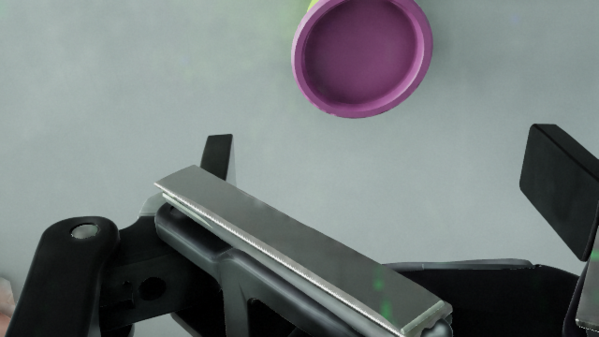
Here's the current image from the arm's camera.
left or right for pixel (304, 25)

left

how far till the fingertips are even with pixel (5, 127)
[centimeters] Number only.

9.4

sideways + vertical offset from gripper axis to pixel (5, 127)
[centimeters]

15.3 left and 3.1 down

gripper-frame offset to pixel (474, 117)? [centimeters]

6.9 right, 3.0 down and 9.0 forward

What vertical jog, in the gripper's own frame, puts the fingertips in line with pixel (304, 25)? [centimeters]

2.7 up

